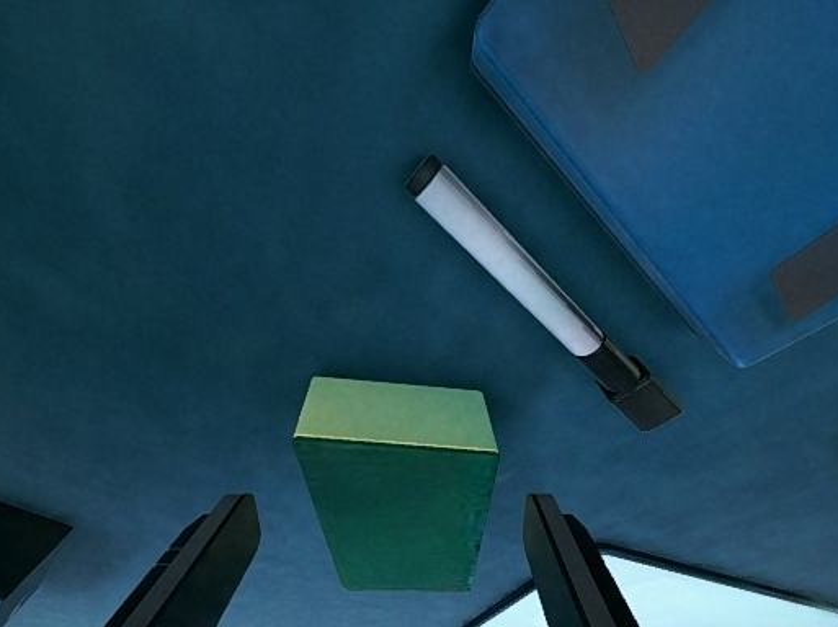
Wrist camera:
What is the forward (approach-axis) distance from the jaw tips to the black box at (12, 551)?
1.3 in forward.
What is the forward (approach-axis) distance from the jaw tips to the spot at (329, 626)?
3.6 in forward.
What is the forward (approach-axis) distance from the jaw tips to the spot at (113, 404)?
1.1 in forward.
What is the forward (approach-axis) distance from the jaw tips to the spot at (623, 257)?
0.4 in forward.
You're looking through the wrist camera. How would you move to aim straight at the black box at (12, 551)?
Move 7.6 in to the left and 2.5 in down to align with the black box at (12, 551).
Should the end effector go left or right so it's aligned with the spot at (113, 404)?
The answer is left.
Which way should the end effector shift to line up with the spot at (329, 626), left or right?
Easy: left.
